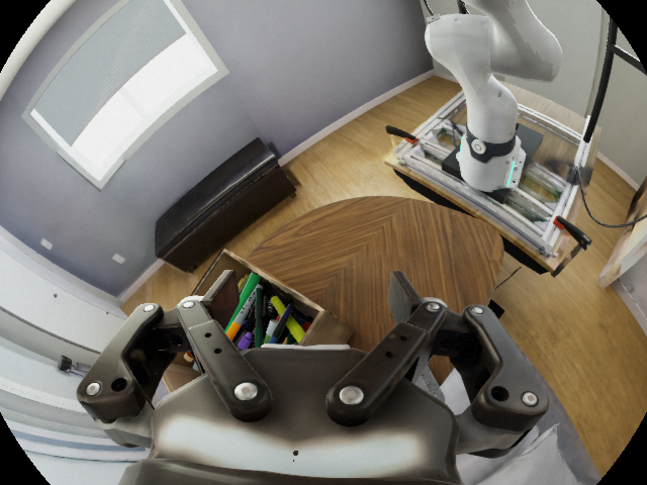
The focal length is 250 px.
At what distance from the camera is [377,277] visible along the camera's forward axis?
1.179ft

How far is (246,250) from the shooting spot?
6.477 ft

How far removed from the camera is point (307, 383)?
63 mm

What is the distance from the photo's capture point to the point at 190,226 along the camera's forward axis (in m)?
1.738

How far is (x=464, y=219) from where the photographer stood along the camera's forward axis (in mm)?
350

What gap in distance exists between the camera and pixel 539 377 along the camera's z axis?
0.519 m

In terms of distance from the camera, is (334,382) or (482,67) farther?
(482,67)

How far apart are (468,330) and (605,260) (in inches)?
74.06

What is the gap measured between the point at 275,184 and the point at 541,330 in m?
2.032

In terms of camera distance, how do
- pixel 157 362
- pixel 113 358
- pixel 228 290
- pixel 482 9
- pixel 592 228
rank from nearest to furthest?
pixel 113 358
pixel 157 362
pixel 228 290
pixel 482 9
pixel 592 228

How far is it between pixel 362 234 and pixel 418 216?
0.096 m

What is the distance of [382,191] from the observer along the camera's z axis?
1768 mm

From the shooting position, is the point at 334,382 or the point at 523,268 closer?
the point at 334,382

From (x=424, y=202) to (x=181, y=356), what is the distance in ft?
1.571

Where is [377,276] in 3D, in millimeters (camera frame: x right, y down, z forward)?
(79, 49, 360)

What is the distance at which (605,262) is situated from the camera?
0.854m

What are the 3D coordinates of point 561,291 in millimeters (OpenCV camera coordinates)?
(1343, 276, 948)
